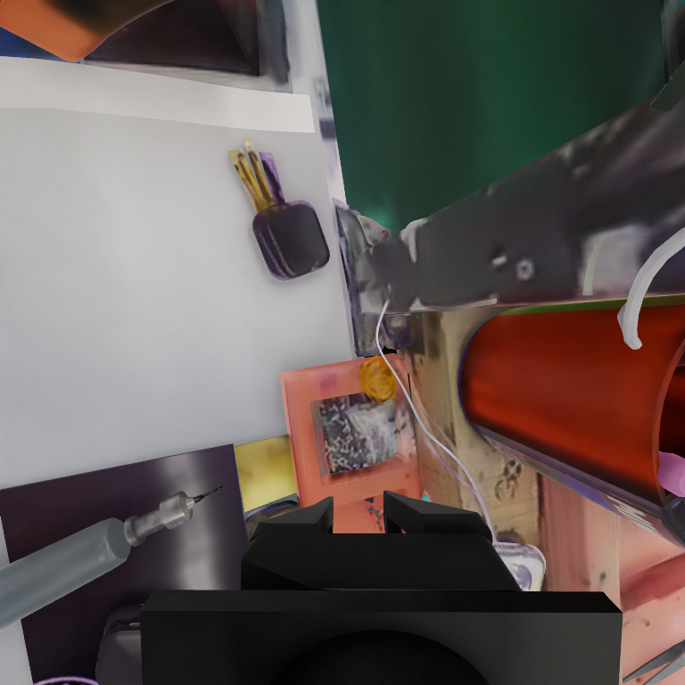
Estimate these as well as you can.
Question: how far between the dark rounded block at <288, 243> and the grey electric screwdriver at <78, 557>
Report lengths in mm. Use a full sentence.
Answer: The dark rounded block at <288, 243> and the grey electric screwdriver at <78, 557> sit about 216 millimeters from each other.

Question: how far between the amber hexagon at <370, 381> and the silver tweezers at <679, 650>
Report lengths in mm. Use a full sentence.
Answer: The amber hexagon at <370, 381> and the silver tweezers at <679, 650> sit about 292 millimeters from each other.

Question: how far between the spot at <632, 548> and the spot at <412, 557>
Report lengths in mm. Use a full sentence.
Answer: The spot at <632, 548> and the spot at <412, 557> sit about 238 millimeters from each other.

